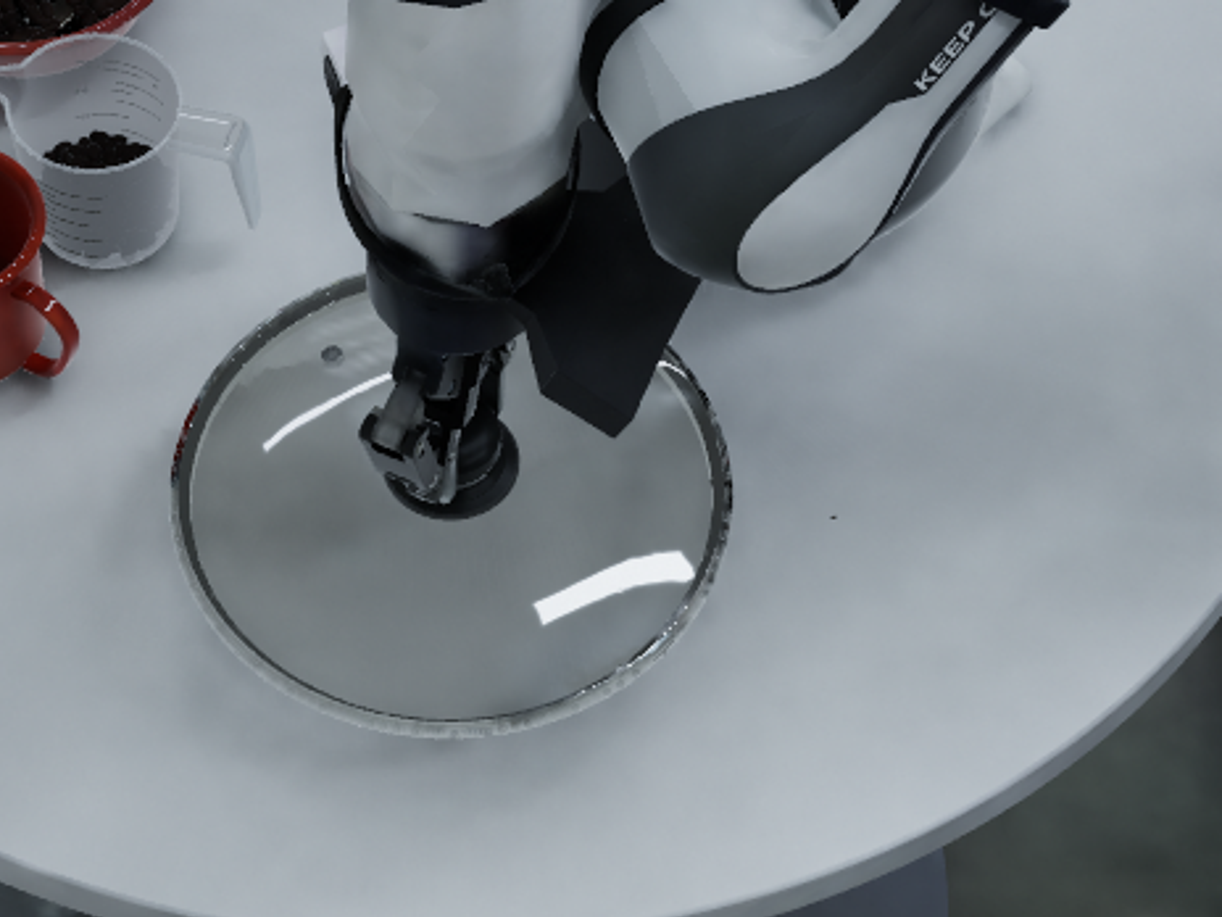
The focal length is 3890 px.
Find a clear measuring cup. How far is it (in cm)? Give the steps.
Location: (119, 101)
Endpoints: (89, 34), (168, 239)
Size in the image = sqrt((168 - 89)**2 + (239 - 34)**2) = 220 px
True size ~ 10.3 cm
Distance = focal length * true size / size in the image = 3890 * 10.3 / 220 = 182.1 cm
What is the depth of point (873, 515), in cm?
179.2
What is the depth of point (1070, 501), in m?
1.800
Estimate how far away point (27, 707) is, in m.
1.725
